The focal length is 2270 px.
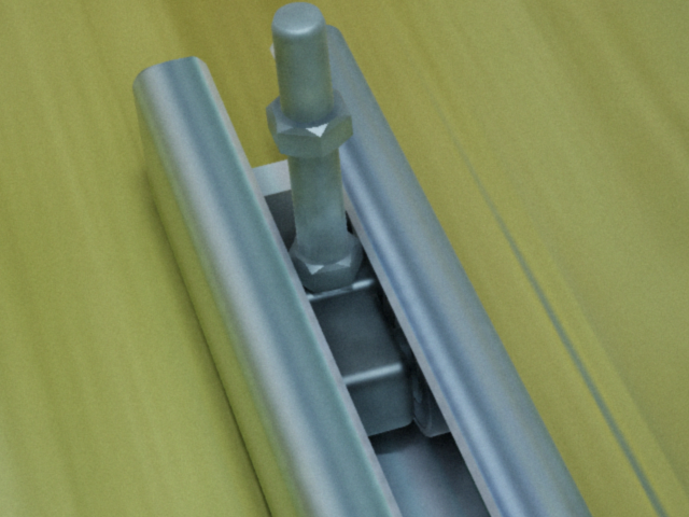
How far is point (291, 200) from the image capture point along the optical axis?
0.52 metres

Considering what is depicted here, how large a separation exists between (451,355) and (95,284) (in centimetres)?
11.7

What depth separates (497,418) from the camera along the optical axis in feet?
1.45

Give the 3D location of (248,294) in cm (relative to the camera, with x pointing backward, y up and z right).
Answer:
(-47.5, -0.8, -2.0)

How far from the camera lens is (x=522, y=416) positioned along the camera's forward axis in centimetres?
44.3

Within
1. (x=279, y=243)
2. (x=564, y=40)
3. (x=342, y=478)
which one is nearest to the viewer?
(x=342, y=478)

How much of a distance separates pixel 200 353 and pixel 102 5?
0.473 feet

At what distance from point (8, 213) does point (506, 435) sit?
175 mm

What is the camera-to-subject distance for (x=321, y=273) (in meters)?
0.48

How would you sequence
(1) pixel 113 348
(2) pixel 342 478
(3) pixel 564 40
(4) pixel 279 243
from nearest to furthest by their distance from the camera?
(2) pixel 342 478
(4) pixel 279 243
(1) pixel 113 348
(3) pixel 564 40

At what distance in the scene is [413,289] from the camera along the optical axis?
0.47 metres

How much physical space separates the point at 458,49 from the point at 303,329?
155mm

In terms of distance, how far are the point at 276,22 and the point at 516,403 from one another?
0.291ft

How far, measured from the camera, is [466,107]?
0.58 m

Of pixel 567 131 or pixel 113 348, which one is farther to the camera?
pixel 567 131

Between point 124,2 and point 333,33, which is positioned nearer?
point 333,33

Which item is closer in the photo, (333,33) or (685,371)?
(685,371)

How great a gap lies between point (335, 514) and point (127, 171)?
169mm

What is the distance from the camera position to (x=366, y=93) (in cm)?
52.5

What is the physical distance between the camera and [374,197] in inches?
19.49

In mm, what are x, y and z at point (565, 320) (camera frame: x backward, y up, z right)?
(-519, -14, 51)

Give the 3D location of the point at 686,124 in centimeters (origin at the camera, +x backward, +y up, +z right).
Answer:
(-56.8, 3.4, 8.6)

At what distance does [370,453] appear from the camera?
1.446 ft
